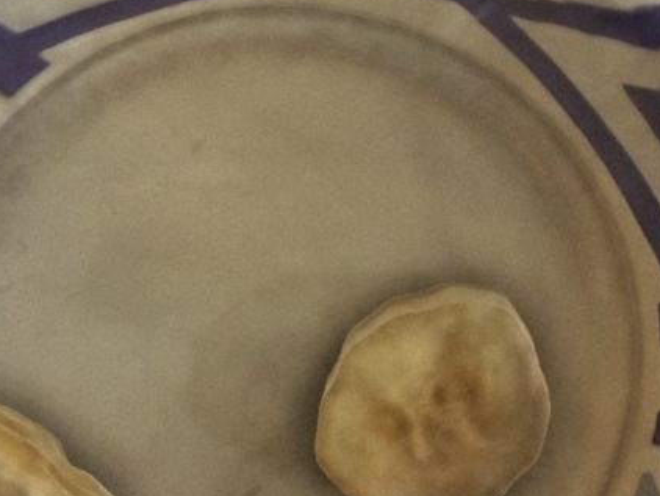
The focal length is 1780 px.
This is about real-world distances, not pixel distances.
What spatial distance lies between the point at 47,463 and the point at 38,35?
0.06m

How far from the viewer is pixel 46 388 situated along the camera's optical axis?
0.25 metres

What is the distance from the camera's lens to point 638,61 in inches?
8.49

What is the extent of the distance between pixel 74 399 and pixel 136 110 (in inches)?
1.62

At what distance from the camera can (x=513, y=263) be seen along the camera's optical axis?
0.25 meters

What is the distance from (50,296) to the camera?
0.813ft

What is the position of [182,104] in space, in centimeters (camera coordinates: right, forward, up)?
(-2.0, 24.6, 1.9)

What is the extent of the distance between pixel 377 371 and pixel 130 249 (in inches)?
1.55

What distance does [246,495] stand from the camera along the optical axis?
252 mm

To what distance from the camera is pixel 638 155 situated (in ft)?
0.76

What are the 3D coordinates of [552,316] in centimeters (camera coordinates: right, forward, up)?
(3.1, 25.1, -1.0)

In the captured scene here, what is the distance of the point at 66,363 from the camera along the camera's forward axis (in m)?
0.25

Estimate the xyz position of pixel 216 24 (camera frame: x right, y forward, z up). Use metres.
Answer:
(-0.015, 0.241, 0.030)

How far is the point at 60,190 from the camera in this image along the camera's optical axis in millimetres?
246

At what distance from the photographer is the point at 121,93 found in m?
0.24

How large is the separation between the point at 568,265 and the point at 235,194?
48 millimetres

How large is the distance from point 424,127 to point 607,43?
3.8 centimetres
